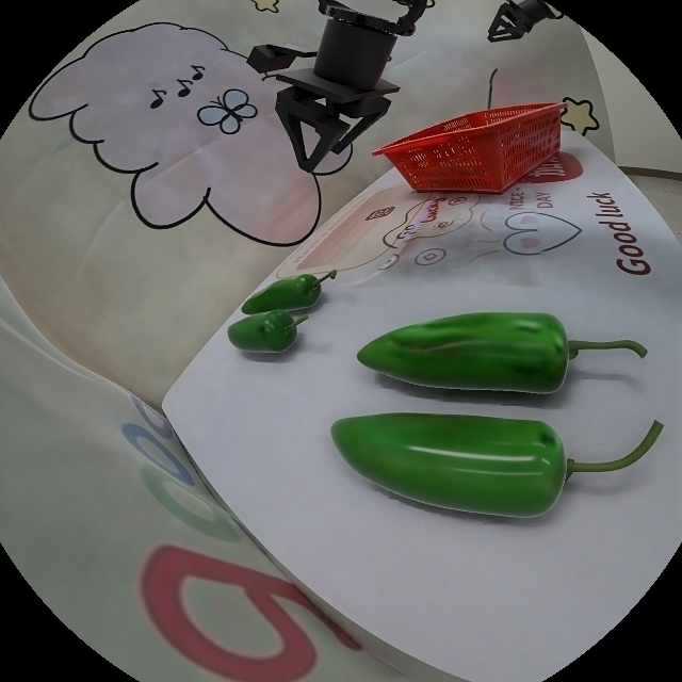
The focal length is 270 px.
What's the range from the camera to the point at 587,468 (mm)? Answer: 64 mm from the camera.
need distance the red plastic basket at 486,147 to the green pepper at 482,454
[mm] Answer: Estimated: 334 mm.
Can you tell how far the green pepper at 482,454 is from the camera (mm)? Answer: Its depth is about 81 mm.
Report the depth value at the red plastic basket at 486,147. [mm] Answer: 234 mm, roughly.
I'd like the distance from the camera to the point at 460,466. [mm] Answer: About 83 mm from the camera.
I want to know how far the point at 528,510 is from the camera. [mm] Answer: Depth: 69 mm.
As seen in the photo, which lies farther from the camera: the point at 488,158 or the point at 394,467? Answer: The point at 488,158 is farther.
